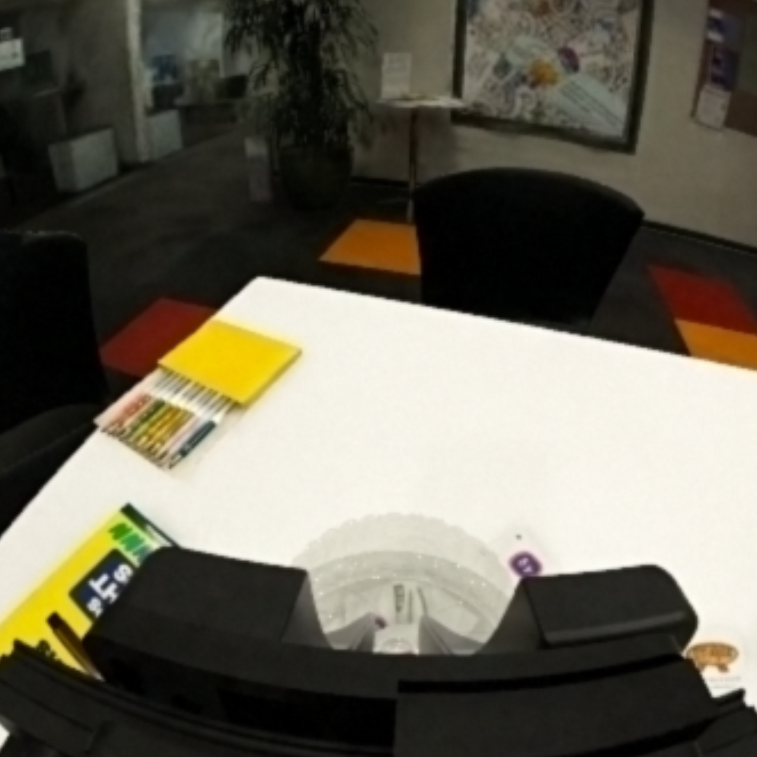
The remaining forward travel before the fingers are even with the yellow pencil pack near (234,373) is 273 mm.
Centering the tool tip on the yellow pencil pack near (234,373) calls for a sideways translation of 162 mm to the left.
